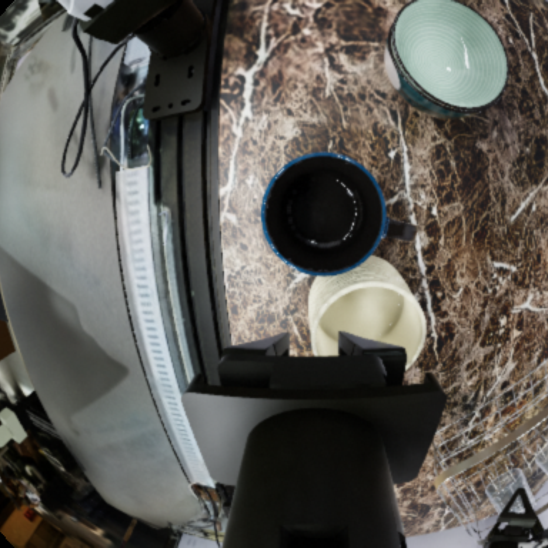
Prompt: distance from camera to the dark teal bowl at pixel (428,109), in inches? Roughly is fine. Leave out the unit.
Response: 8

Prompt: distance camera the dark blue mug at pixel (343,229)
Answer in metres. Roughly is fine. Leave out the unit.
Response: 0.26

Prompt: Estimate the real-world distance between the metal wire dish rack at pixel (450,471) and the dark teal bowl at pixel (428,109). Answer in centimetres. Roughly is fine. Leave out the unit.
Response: 36

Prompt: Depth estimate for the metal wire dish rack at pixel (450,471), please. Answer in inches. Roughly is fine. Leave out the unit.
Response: 9

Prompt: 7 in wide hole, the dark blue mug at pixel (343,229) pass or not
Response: Yes

